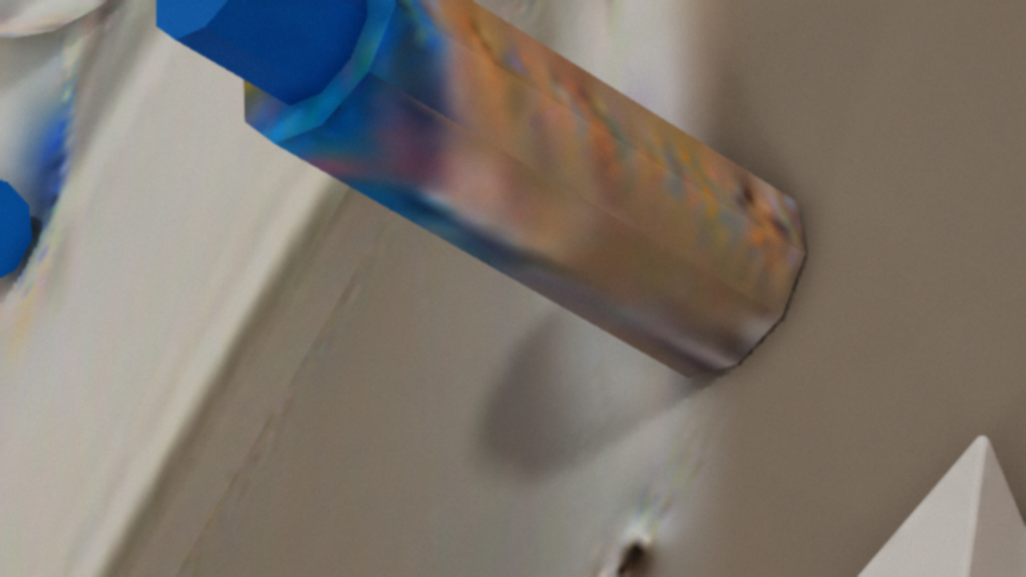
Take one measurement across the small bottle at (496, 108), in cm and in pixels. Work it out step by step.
Physical size: about 3.2 cm
Endpoints: (428, 230), (536, 40)
Size in pixels = sqrt((536 - 428)^2 + (230 - 40)^2) = 219 px
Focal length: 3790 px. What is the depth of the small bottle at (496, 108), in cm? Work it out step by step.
Distance = focal length * physical size / size in pixels = 3790 * 3.2 / 219 = 55.4 cm
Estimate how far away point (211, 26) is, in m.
0.527
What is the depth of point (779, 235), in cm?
58.0
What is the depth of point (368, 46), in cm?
53.5
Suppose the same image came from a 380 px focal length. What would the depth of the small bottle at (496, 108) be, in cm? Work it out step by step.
Distance = focal length * physical size / size in pixels = 380 * 3.2 / 219 = 5.6 cm
